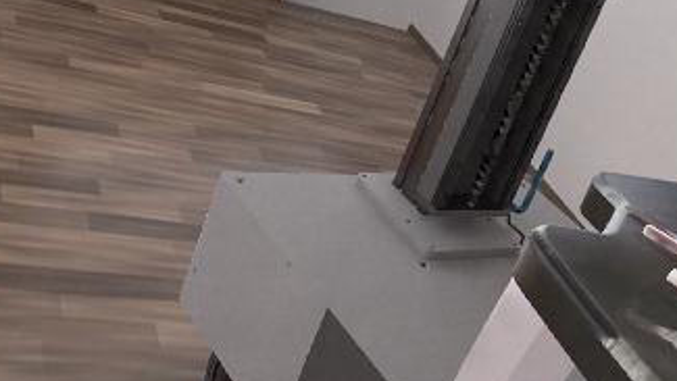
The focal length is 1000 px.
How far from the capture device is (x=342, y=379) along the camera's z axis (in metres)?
1.080

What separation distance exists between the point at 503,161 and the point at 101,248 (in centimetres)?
78.4

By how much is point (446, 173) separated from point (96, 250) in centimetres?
76.7

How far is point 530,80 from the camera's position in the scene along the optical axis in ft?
4.081

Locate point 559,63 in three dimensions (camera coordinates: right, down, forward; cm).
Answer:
(28.5, -16.5, 126.4)

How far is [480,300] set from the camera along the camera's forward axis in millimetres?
1224

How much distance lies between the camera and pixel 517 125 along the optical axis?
4.346 feet

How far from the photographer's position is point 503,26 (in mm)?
1182

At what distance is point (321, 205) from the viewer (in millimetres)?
1309

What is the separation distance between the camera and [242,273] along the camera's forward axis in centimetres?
124.7

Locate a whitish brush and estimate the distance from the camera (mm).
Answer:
[655, 232], 654 mm

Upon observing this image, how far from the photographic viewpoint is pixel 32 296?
1.637 m

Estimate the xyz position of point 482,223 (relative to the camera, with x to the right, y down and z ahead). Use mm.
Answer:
(200, 47, 1383)
